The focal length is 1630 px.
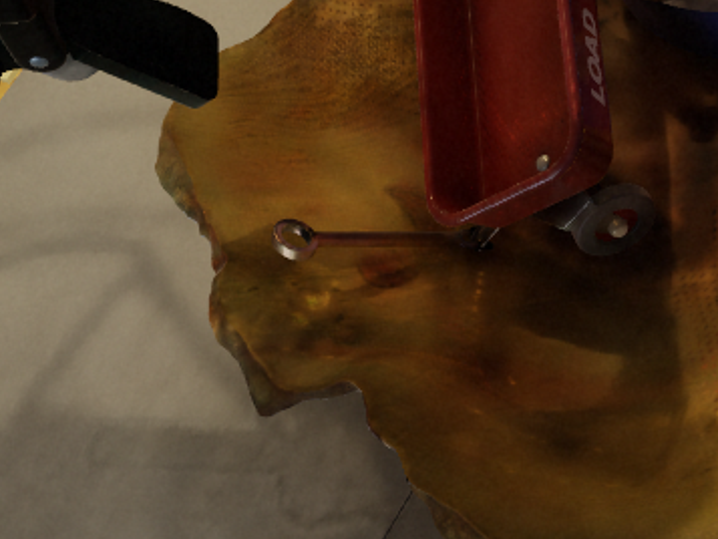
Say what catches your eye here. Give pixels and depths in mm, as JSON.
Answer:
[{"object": "red open container", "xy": [491, 1], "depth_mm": 422}]

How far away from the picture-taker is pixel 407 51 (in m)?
0.449

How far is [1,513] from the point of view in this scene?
0.472m

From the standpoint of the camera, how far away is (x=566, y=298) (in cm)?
40.3

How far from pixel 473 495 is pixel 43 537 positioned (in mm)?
156

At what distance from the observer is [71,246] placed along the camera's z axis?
1.684 feet

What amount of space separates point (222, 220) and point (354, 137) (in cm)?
4.7

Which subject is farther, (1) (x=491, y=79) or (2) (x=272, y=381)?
(1) (x=491, y=79)

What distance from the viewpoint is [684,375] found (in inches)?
14.86

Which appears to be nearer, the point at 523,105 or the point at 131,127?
the point at 523,105

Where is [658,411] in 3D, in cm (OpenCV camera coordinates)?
(6.9, 3.3, 37.6)

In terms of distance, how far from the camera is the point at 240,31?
53.1 centimetres

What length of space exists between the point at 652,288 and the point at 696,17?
0.071 meters

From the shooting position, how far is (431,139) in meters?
0.403

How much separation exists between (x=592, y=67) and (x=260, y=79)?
10.9 cm

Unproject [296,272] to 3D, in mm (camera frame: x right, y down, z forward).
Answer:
(-16, 1, 410)

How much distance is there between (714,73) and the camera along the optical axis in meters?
0.425

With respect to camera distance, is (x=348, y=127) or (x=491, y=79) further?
(x=348, y=127)
